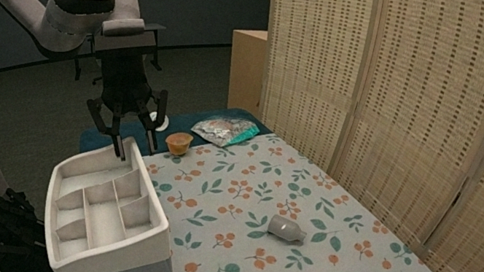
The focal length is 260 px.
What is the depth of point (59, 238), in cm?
29.6
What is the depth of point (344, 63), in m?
0.85
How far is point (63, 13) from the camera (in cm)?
34.1
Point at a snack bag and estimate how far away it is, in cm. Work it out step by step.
Position in the image: (242, 130)
Edge pixels: (193, 126), (253, 135)
Apparent span = √((253 − 193)² + (135 − 126)²) = 61 px
Actual span ≈ 22.4 cm
Depth = focal length × actual span ÷ apparent span = 260 × 22.4 ÷ 61 = 95.5 cm
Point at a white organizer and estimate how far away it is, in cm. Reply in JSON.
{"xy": [130, 262], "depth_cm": 27.7}
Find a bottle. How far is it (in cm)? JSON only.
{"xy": [291, 233], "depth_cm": 53.0}
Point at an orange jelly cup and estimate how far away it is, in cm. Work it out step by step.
Position in the image: (178, 143)
Edge pixels: (172, 153), (182, 132)
Apparent span = √((182 − 172)² + (153 − 132)²) = 23 px
Actual span ≈ 7.6 cm
Depth = focal length × actual span ÷ apparent span = 260 × 7.6 ÷ 23 = 85.9 cm
